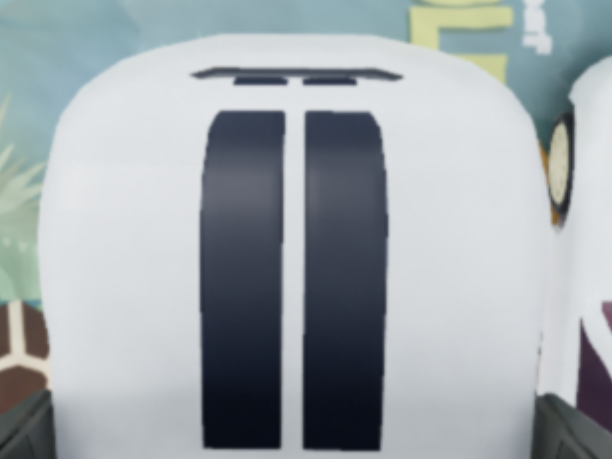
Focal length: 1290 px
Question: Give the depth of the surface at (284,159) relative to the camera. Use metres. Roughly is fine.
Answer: About 0.13 m.

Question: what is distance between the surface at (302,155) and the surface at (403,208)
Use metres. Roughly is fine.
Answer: About 0.01 m.

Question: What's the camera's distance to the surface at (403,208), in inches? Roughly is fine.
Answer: About 5 in.

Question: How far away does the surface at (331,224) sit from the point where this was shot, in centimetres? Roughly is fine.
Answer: About 13 cm.

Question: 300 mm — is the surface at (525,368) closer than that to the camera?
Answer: Yep.

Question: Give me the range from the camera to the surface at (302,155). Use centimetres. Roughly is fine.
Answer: About 13 cm.

